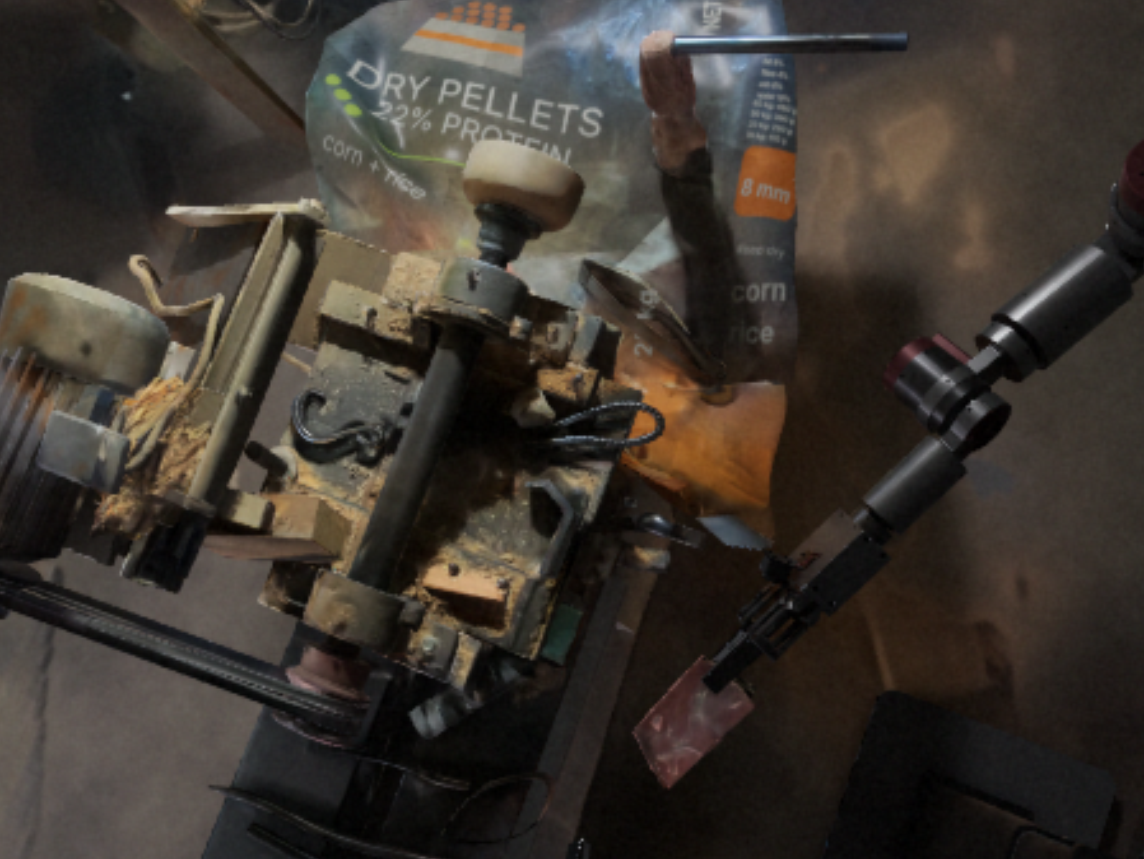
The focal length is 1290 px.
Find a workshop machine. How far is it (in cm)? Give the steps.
Location: (472, 483)
Edge pixels: (395, 661), (568, 306)
Size in the image = √((568 - 395)² + (661 - 306)²) = 395 px
True size ≈ 42.2 cm
Distance from the camera = focal length · true size / size in the image = 1290 · 42.2 / 395 = 137.8 cm
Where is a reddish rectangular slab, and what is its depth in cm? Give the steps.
Location: (691, 707)
Edge pixels: (666, 693), (716, 744)
Size in the image = √((716 - 666)² + (744 - 693)²) = 71 px
True size ≈ 7.4 cm
Distance from the camera = focal length · true size / size in the image = 1290 · 7.4 / 71 = 134.5 cm
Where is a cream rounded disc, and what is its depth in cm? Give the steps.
Location: (505, 161)
Edge pixels: (466, 163), (577, 204)
Size in the image = √((577 - 466)² + (204 - 163)²) = 118 px
True size ≈ 12.5 cm
Distance from the camera = focal length · true size / size in the image = 1290 · 12.5 / 118 = 136.7 cm
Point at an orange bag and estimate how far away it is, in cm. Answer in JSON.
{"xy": [729, 493], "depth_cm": 162.5}
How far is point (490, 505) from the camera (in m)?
1.412
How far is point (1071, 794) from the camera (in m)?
2.270
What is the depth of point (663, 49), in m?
1.400
